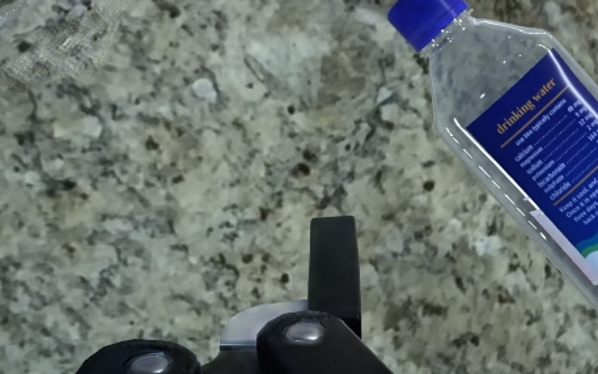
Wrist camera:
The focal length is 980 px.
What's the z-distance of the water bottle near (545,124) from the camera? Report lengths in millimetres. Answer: 398 mm from the camera.
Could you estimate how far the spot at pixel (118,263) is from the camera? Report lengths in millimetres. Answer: Looks like 474 mm.
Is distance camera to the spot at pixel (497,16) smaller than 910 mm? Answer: Yep
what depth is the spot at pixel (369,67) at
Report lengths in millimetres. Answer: Estimated at 464 mm.
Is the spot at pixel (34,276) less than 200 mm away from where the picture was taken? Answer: Nope
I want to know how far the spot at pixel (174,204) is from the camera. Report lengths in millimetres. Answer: The spot at pixel (174,204) sits about 471 mm away.
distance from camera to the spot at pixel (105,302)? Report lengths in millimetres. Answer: The spot at pixel (105,302) sits about 475 mm away.
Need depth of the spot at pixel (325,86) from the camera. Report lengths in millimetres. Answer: Estimated at 465 mm.
